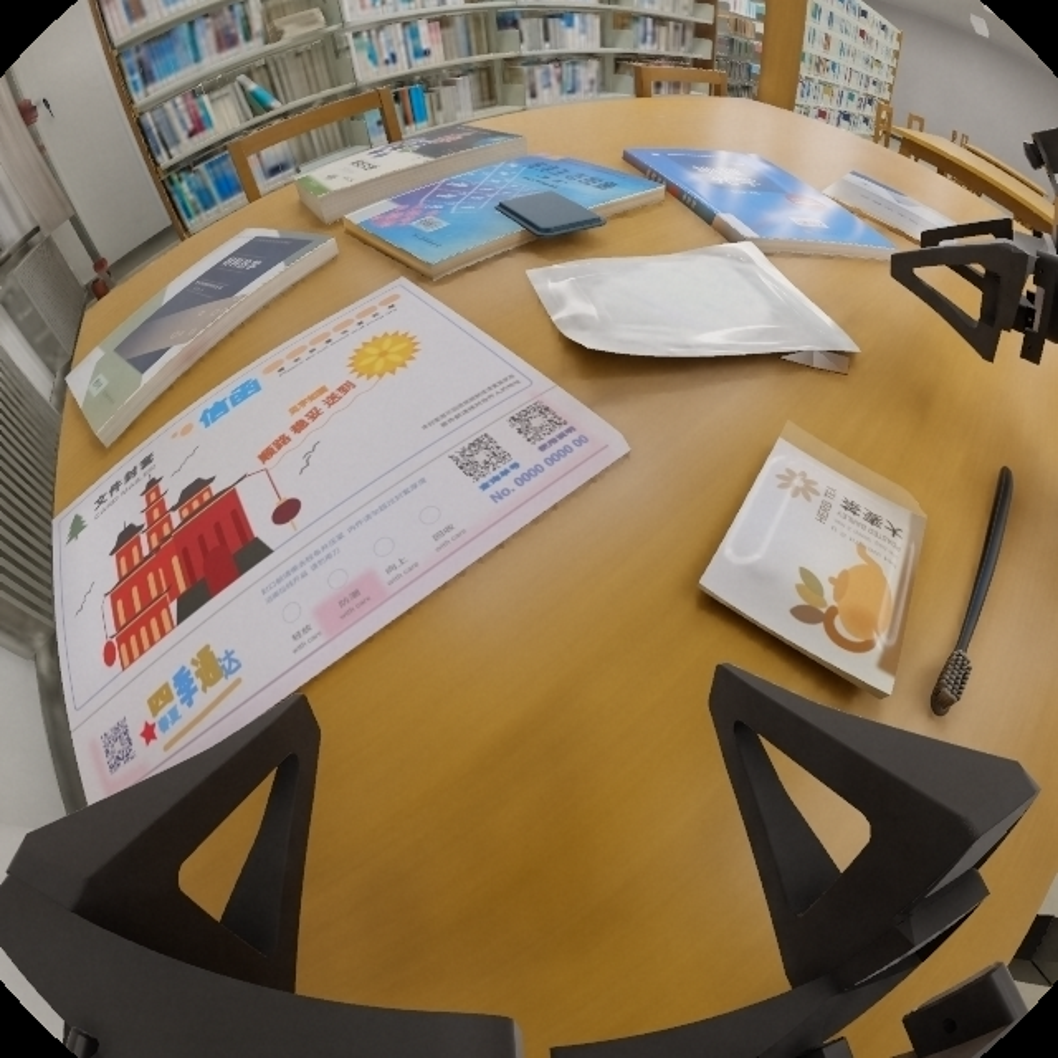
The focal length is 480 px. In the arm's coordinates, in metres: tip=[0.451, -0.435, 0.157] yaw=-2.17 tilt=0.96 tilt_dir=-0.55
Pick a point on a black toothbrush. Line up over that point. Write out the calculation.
Black toothbrush: pixel (956, 670)
Spot straight below the gripper: (529, 735)
Gap right in the picture ≈ 0.174 m
Gap up in the picture ≈ -0.015 m (measured parallel to the ground, though from here the point appears above the landing spot)
Picture right, in the arm's axes = (cos(yaw), sin(yaw)) = (cos(-2.17), sin(-2.17)) = (-0.564, -0.826)
Picture up, in the arm's axes = (-sin(yaw), cos(yaw)) = (0.826, -0.564)
Move = gap right × picture right + gap up × picture up = 0.174 × (-0.564, -0.826) + (-0.015) × (0.826, -0.564) = (-0.111, -0.135) m
New position = tip + move = (0.451, -0.435) + (-0.111, -0.135) = (0.340, -0.570) m
Distance to move = √((-0.111)² + (-0.135)²) = 0.175 m
Lined up before the move (within 0.02 m)? 0.175 ≥ 0.02, so no
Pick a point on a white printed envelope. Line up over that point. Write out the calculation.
White printed envelope: pixel (227, 557)
Spot straight below the gripper: (529, 735)
Gap right in the picture ≈ -0.139 m
Gap up in the picture ≈ 0.085 m
Picture right, in the arm's axes = (cos(yaw), sin(yaw)) = (cos(-2.17), sin(-2.17)) = (-0.564, -0.826)
Picture up, in the arm's axes = (-sin(yaw), cos(yaw)) = (0.826, -0.564)
Move = gap right × picture right + gap up × picture up = -0.139 × (-0.564, -0.826) + 0.085 × (0.826, -0.564) = (0.149, 0.067) m
New position = tip + move = (0.451, -0.435) + (0.149, 0.067) = (0.600, -0.368) m
Distance to move = √(0.149² + 0.067²) = 0.163 m
Lined up before the move (within 0.02 m)? 0.163 ≥ 0.02, so no
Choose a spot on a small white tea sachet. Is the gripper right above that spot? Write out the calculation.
Small white tea sachet: pixel (837, 554)
Spot straight below the gripper: (529, 735)
Gap right in the picture ≈ 0.132 m
Gap up in the picture ≈ 0.046 m
Picture right, in the arm's axes = (cos(yaw), sin(yaw)) = (cos(-2.17), sin(-2.17)) = (-0.564, -0.826)
Picture up, in the arm's axes = (-sin(yaw), cos(yaw)) = (0.826, -0.564)
Move = gap right × picture right + gap up × picture up = 0.132 × (-0.564, -0.826) + 0.046 × (0.826, -0.564) = (-0.036, -0.135) m
New position = tip + move = (0.451, -0.435) + (-0.036, -0.135) = (0.415, -0.570) m
Distance to move = √((-0.036)² + (-0.135)²) = 0.140 m
Lined up (within 0.02 m)? 0.140 ≥ 0.02, so no
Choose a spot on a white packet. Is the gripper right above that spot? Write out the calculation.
White packet: pixel (757, 303)
Spot straight below the gripper: (529, 735)
Gap right in the picture ≈ 0.172 m
Gap up in the picture ≈ 0.230 m
Picture right, in the arm's axes = (cos(yaw), sin(yaw)) = (cos(-2.17), sin(-2.17)) = (-0.564, -0.826)
Picture up, in the arm's axes = (-sin(yaw), cos(yaw)) = (0.826, -0.564)
Move = gap right × picture right + gap up × picture up = 0.172 × (-0.564, -0.826) + 0.230 × (0.826, -0.564) = (0.093, -0.272) m
New position = tip + move = (0.451, -0.435) + (0.093, -0.272) = (0.544, -0.707) m
Distance to move = √(0.093² + (-0.272)²) = 0.287 m
Lined up (within 0.02 m)? 0.287 ≥ 0.02, so no
